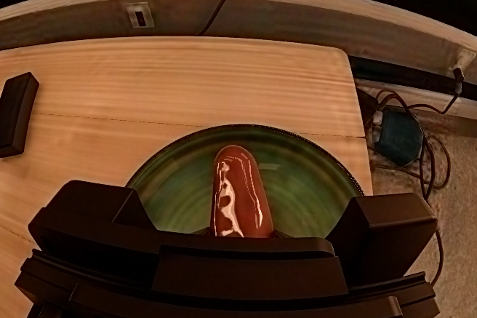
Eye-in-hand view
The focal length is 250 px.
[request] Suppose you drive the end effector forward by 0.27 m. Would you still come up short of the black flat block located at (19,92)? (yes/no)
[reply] no
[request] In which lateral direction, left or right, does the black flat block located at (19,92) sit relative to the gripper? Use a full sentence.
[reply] Relative to the end effector, the black flat block located at (19,92) falls on the left.
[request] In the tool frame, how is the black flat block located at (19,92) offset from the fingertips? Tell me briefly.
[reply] Go 0.305 m left, 0.062 m up and 0.128 m forward.
